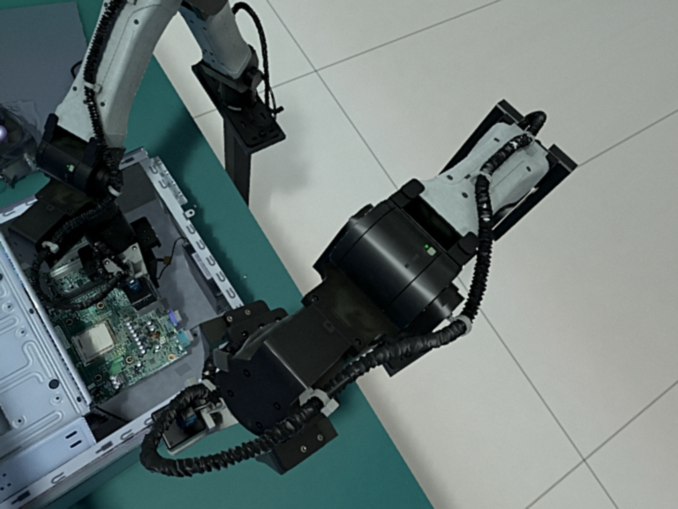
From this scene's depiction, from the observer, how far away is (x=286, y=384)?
11.70 inches

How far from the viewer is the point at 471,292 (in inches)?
13.24

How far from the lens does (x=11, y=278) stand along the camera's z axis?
0.67m

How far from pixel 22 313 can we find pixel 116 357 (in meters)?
0.15

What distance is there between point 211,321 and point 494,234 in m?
0.29

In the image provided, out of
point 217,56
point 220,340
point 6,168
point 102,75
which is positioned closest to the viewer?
point 220,340

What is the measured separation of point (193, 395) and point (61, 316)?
53.2cm

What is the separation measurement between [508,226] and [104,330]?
1.903ft

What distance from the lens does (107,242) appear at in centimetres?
68.7

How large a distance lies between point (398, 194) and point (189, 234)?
445 mm

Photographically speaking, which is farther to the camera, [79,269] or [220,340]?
[79,269]

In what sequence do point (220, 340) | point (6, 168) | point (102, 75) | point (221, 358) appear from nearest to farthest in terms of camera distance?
point (221, 358), point (220, 340), point (102, 75), point (6, 168)

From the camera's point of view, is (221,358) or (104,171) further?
(104,171)

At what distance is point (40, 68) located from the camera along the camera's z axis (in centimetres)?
94.2

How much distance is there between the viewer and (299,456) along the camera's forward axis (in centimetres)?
43.1

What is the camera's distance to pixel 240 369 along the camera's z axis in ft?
1.03

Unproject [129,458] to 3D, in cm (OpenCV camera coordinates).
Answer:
(-26.1, 25.3, 66.3)

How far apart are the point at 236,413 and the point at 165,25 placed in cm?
44.3

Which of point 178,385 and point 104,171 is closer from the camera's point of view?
point 104,171

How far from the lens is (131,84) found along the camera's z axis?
584mm

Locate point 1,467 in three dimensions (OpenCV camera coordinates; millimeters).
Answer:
(-374, 235, 590)

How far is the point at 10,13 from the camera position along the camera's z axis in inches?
38.23

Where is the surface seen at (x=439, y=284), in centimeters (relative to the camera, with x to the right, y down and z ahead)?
(6.0, 1.8, 31.7)
